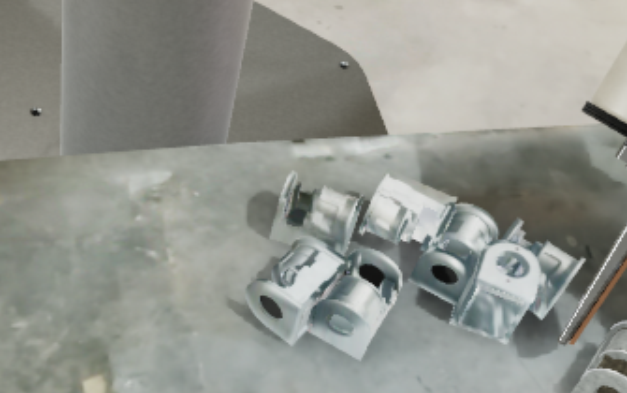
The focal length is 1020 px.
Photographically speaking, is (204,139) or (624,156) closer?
(624,156)

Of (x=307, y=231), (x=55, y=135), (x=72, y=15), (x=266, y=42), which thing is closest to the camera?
(x=307, y=231)

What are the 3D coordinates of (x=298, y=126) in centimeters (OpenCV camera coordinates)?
(-1.7, -7.7, 113.1)

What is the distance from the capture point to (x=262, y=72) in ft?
3.865

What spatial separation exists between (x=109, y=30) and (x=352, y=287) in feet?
1.378

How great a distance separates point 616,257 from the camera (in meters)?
0.446

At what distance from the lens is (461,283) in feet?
1.555

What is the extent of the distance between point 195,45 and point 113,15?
0.068 meters

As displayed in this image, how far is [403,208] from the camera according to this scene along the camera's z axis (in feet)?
1.591

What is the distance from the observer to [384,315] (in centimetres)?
46.6

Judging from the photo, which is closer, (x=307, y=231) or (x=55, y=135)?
(x=307, y=231)

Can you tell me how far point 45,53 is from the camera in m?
1.129

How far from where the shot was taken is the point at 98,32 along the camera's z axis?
2.616ft

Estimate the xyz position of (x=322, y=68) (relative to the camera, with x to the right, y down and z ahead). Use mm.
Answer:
(11, -150, 1203)

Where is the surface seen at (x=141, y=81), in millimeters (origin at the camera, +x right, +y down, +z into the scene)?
(-138, -92, 820)

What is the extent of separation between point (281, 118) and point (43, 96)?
0.845 ft

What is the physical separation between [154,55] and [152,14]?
0.133ft

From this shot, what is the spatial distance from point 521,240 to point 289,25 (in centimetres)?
78.2

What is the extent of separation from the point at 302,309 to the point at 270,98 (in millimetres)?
739

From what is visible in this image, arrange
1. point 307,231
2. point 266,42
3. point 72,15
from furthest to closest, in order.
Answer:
point 266,42 → point 72,15 → point 307,231

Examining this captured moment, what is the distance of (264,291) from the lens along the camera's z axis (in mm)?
440

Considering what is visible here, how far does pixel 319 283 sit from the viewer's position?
0.443 metres

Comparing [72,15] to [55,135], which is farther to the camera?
[55,135]
